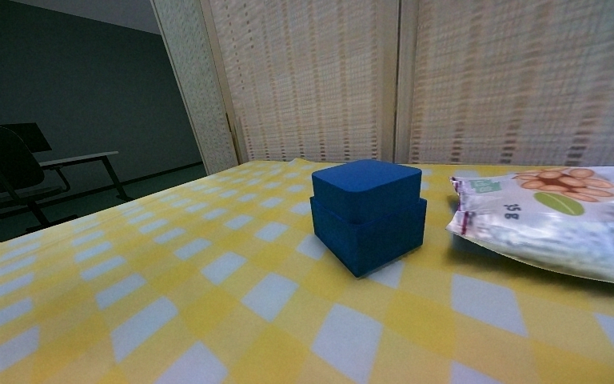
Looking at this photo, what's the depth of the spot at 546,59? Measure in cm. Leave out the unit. 24.8
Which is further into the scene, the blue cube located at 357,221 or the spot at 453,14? spot at 453,14
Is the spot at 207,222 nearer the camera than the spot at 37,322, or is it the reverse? spot at 37,322
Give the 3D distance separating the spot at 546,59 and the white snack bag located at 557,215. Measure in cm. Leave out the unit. 29.4
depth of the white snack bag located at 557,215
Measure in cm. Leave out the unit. 10.3
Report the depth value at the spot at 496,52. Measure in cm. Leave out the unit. 27.3
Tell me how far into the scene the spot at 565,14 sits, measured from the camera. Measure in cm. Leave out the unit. 22.9
